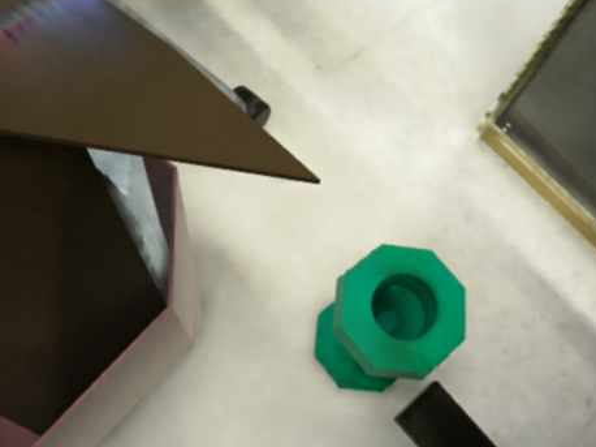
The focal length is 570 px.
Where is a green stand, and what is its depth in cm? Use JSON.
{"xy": [384, 306], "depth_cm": 61.6}
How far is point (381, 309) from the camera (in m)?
0.62
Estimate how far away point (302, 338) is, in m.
0.73
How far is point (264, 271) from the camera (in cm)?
75.6
